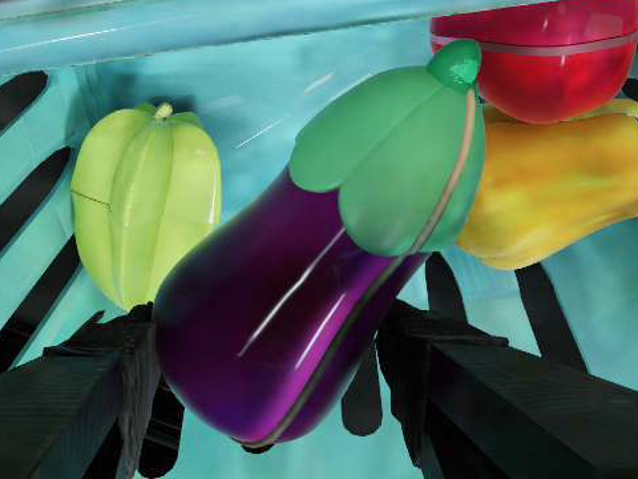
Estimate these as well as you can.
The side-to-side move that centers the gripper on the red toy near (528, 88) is 7 cm to the right.
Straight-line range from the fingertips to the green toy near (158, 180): 10 cm.
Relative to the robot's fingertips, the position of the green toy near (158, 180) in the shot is higher.
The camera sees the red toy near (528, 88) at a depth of 20 cm.
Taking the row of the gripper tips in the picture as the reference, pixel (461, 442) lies below it.
